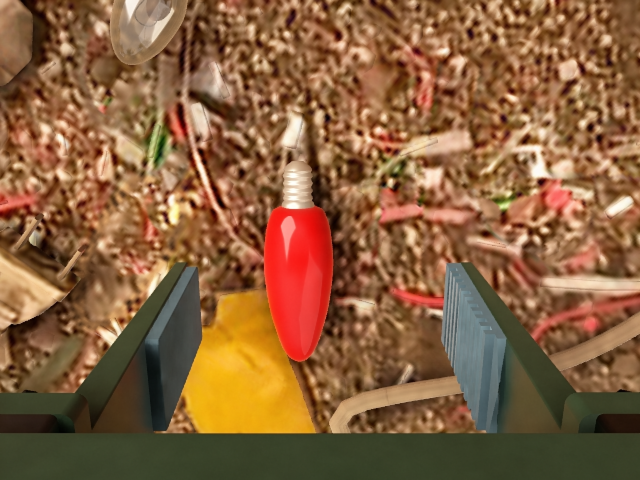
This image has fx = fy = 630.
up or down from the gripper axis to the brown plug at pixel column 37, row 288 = down
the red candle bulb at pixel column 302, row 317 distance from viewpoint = 21.4 centimetres
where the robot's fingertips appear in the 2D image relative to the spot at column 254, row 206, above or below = below
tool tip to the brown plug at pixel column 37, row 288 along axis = 3.9 centimetres
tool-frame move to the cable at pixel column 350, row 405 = right by 1.0 centimetres, down by 6.0 centimetres and forward by 4.1 centimetres
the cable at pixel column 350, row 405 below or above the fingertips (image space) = below
